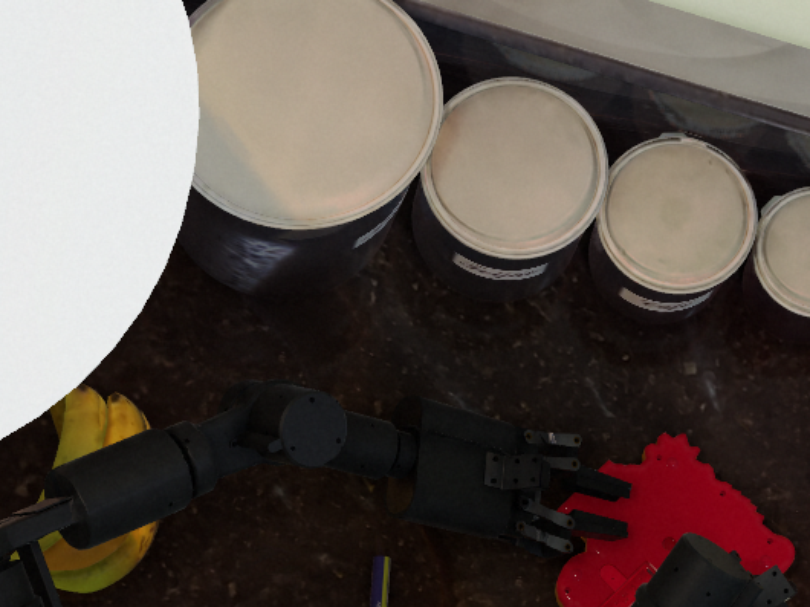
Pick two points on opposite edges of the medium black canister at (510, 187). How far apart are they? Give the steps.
Real span ~ 15.2 cm
Opposite edges: (486, 254), (548, 84)
Span in pixels = sqrt((548 - 486)**2 + (254 - 84)**2) = 181 px
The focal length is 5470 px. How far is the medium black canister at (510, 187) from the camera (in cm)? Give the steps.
Depth = focal length * real span / span in pixels = 5470 * 15.2 / 181 = 459.4 cm
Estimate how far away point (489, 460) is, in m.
4.31
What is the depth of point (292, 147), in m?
4.25
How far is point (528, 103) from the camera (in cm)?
437.6
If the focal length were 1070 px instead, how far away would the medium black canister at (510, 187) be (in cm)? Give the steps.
Depth = focal length * real span / span in pixels = 1070 * 15.2 / 181 = 89.9 cm
